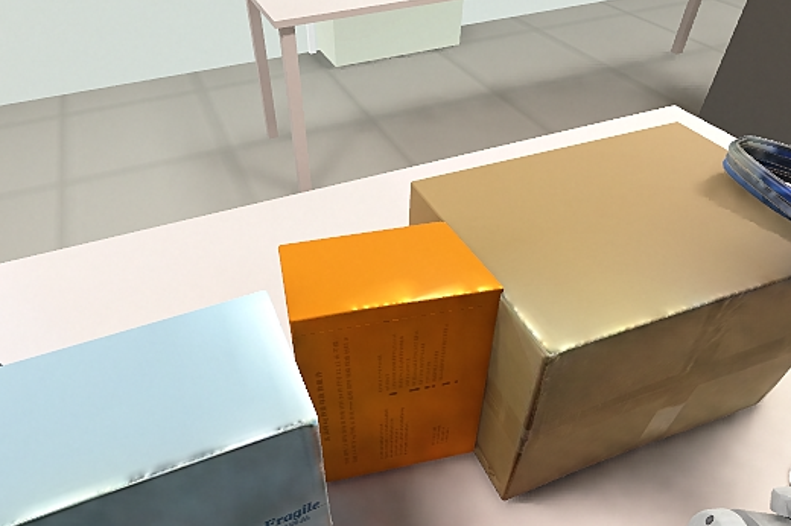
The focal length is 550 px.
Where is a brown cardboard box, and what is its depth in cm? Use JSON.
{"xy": [650, 309], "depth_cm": 49.7}
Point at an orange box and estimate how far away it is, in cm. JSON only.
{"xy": [364, 400], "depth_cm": 58.7}
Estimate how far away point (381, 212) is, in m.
1.09
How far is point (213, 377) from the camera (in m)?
0.46
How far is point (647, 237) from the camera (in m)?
0.57
